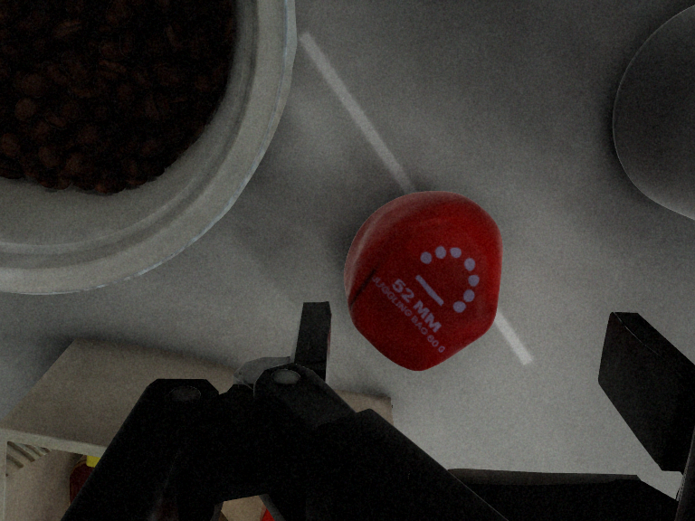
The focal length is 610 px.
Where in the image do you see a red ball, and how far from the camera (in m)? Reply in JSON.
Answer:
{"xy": [414, 318], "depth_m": 0.194}

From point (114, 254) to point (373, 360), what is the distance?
11.6 cm

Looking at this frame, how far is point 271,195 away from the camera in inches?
9.06

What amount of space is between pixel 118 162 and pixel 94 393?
0.268 ft

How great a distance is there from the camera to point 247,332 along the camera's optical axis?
24.8cm

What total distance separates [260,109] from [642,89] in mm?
123

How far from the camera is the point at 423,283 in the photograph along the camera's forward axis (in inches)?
7.52

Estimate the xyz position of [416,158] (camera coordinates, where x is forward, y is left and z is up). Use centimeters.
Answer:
(22.6, -2.5, 3.7)

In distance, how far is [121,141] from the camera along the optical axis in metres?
0.205

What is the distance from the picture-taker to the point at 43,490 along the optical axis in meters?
0.233

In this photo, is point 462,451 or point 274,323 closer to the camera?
point 274,323

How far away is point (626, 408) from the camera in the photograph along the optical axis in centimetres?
14.9

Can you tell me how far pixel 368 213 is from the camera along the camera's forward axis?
23.2cm

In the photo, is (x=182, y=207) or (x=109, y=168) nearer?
(x=182, y=207)

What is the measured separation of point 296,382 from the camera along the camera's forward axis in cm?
11.5

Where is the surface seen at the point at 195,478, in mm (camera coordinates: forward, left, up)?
(111, 28, -40)

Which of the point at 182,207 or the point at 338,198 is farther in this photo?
the point at 338,198

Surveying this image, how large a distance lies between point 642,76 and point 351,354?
145mm

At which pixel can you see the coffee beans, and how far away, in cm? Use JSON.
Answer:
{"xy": [114, 75], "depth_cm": 18.8}
